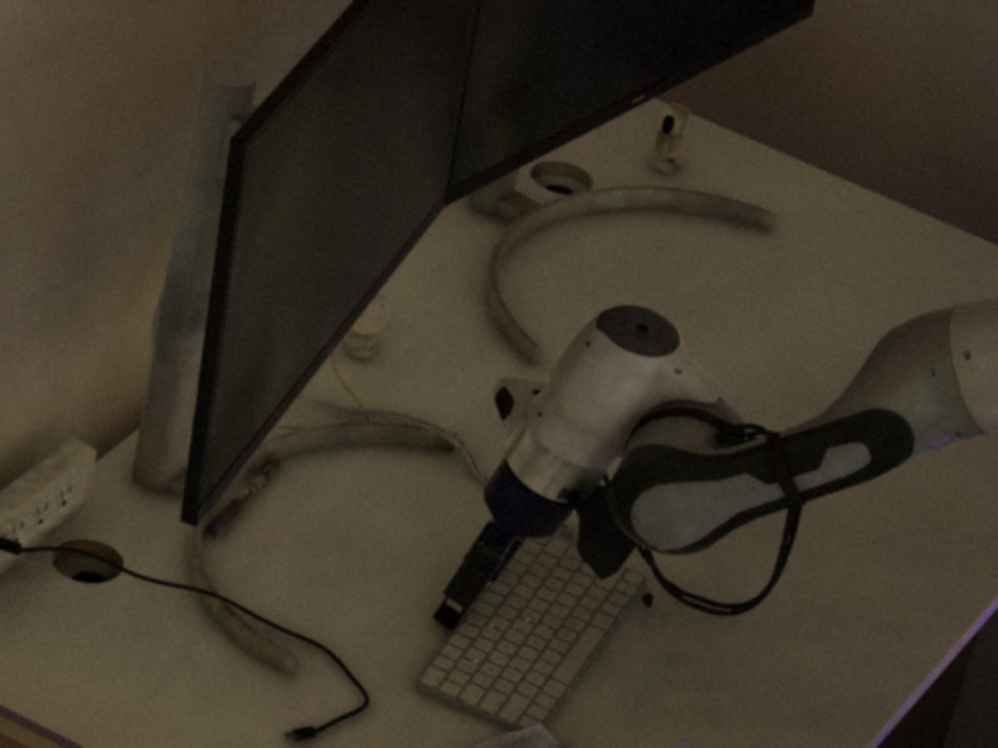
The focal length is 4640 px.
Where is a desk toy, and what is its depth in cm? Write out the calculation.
Pixel: (675, 134)
Opposite edges: (663, 171), (678, 103)
Apparent size = √((678 − 663)² + (171 − 103)²) = 70 px
True size ≈ 7.2 cm
Distance = focal length × true size ÷ apparent size = 4640 × 7.2 ÷ 70 = 477.3 cm
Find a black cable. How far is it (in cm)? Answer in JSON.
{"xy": [298, 734], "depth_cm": 390.5}
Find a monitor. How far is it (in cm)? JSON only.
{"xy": [572, 78], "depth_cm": 439.0}
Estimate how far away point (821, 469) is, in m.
3.830
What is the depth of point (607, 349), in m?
3.895
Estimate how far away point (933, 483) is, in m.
4.400
